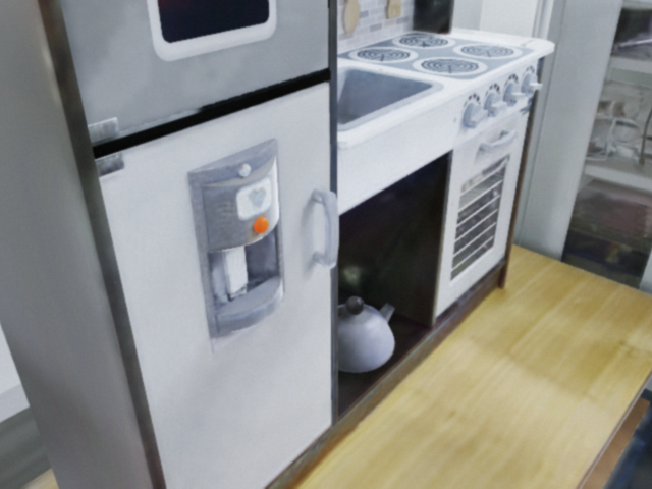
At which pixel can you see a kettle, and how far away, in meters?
(355, 351), 0.939 meters

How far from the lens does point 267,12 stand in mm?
527

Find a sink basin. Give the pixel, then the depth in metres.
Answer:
(371, 99), 0.922 metres

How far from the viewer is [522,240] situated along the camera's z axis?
62.27 inches

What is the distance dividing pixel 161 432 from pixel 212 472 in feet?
0.395

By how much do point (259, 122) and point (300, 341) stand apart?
0.296 meters

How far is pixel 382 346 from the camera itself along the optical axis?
0.955m

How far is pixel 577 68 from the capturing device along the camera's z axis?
4.347 ft

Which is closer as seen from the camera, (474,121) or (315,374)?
(315,374)

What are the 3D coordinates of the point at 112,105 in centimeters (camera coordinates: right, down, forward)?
(-15.7, -10.2, 44.0)

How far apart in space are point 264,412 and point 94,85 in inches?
17.71

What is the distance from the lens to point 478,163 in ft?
3.336

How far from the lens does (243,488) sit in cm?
75.0

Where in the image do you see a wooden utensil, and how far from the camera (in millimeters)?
(350, 9), 1022 millimeters

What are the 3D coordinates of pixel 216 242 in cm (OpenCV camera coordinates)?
(-10.2, -0.1, 55.4)

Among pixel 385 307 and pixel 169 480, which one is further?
pixel 385 307

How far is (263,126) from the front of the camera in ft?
1.869

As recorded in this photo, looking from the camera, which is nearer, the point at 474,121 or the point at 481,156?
the point at 474,121

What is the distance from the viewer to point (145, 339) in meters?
0.541

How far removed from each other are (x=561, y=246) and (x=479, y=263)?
450 millimetres
